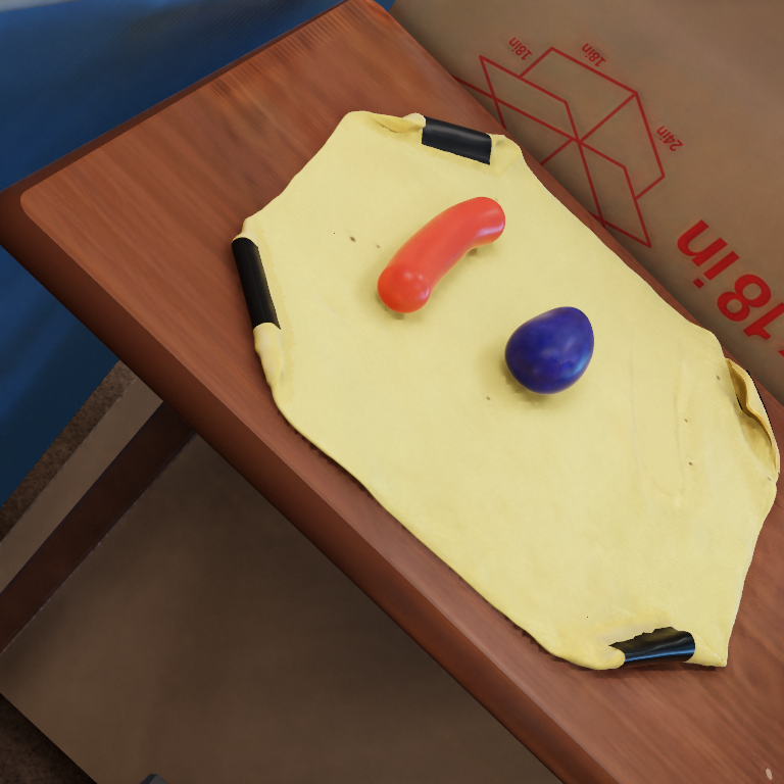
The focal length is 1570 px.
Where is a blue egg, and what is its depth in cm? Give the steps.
Location: (557, 363)
Edge pixels: (534, 316), (570, 387)
Span in the image = √((570 − 534)² + (387 − 316)²) = 80 px
Physical span ≈ 3.9 cm
Depth = focal length × physical span / span in the image = 1570 × 3.9 / 80 = 76.5 cm
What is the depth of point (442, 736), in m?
1.16
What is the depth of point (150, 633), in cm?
123.0
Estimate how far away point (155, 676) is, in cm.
125.0
